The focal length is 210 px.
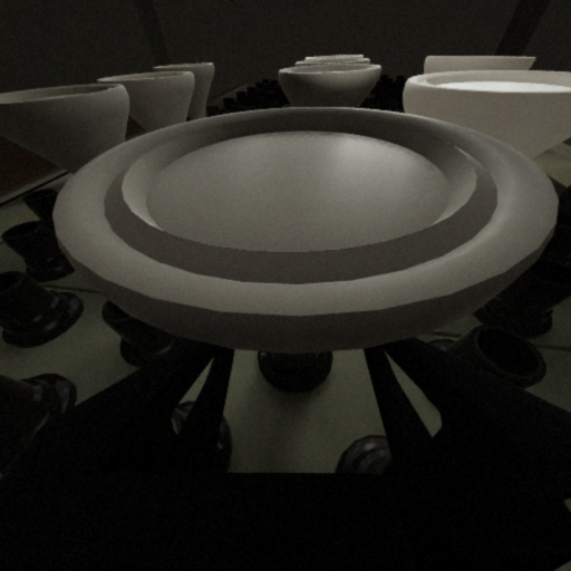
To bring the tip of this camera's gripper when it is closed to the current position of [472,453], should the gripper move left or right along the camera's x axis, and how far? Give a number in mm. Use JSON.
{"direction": "right", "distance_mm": 35}

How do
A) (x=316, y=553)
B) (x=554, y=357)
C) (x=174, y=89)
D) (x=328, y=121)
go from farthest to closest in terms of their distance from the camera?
(x=174, y=89), (x=554, y=357), (x=328, y=121), (x=316, y=553)

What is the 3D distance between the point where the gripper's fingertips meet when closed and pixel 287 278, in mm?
87

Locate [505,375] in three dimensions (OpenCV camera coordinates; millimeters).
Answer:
(116, 47, 113)

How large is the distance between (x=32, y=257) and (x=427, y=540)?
1.224 feet

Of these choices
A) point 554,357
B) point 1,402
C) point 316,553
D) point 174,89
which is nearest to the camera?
point 316,553

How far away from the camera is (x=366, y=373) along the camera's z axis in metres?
0.165

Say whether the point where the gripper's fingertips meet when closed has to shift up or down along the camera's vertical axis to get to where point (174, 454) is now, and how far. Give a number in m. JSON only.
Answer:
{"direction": "down", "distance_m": 0.030}

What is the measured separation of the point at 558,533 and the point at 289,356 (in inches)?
4.10

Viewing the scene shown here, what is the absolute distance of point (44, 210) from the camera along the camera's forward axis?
28.4 centimetres

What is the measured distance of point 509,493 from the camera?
0.150 ft

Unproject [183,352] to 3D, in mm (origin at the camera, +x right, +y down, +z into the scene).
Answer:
(-34, 23, 72)

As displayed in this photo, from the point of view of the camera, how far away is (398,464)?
8.1cm

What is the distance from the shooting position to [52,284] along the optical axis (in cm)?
24.2

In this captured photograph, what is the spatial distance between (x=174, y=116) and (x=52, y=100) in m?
0.173

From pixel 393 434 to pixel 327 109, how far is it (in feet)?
0.464

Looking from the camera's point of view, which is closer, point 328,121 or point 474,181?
point 474,181

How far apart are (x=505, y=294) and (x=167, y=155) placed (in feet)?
0.820

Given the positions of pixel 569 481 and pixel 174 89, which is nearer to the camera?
pixel 569 481

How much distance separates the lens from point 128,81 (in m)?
0.252

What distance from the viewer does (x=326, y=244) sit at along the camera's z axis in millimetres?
43

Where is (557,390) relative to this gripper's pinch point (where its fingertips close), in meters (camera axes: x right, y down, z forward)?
(0.186, 0.056, 0.035)

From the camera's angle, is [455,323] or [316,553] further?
[455,323]

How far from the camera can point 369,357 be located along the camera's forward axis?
103mm

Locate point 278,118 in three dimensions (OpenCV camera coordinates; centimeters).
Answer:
(-0.3, -7.5, 9.6)

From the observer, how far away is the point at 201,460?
8.1cm

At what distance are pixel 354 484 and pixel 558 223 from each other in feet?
1.006
